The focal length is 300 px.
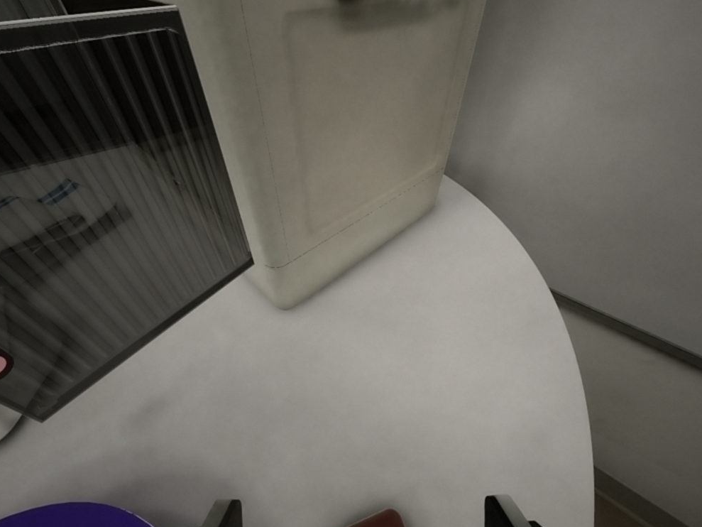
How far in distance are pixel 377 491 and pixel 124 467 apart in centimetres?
18.8

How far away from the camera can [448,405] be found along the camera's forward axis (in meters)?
0.26

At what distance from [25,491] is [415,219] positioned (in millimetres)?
454

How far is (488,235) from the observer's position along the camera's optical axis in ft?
1.40

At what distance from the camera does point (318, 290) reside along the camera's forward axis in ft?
1.16

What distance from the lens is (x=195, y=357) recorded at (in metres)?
0.29

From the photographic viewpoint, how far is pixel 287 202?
248 millimetres

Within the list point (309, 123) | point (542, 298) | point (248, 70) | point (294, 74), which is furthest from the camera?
point (542, 298)

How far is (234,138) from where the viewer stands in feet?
0.66

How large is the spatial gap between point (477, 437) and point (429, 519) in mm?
70

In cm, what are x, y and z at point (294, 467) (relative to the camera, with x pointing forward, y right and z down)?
(23.1, -4.3, 15.3)

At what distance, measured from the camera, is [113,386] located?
272 millimetres

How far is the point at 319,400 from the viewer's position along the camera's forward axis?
265 mm

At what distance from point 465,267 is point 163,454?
0.35 metres

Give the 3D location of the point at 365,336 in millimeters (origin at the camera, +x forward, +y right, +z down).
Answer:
(311, 15, 74)

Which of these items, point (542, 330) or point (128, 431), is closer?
point (128, 431)

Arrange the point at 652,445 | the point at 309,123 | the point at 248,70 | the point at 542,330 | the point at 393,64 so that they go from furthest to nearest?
the point at 652,445
the point at 542,330
the point at 393,64
the point at 309,123
the point at 248,70

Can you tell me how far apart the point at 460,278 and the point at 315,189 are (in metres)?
0.21

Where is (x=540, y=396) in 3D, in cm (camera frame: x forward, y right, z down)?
(27.0, 16.9, 11.8)

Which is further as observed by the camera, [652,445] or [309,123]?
[652,445]

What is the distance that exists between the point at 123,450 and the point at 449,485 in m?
0.25

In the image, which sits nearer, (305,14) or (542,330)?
(305,14)

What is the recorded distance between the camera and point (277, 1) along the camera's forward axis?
0.550 ft
